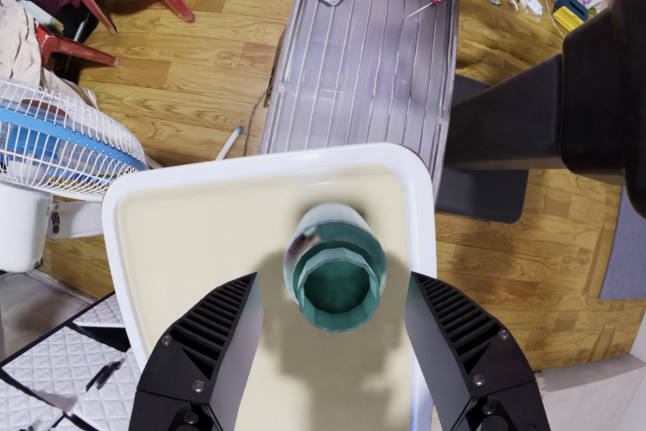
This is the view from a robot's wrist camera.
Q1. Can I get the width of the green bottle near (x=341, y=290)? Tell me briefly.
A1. Close to 5.0 cm.

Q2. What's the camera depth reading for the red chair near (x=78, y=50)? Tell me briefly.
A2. 91.7 cm or so.

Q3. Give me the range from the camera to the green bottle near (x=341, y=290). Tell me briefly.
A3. Around 14.0 cm.

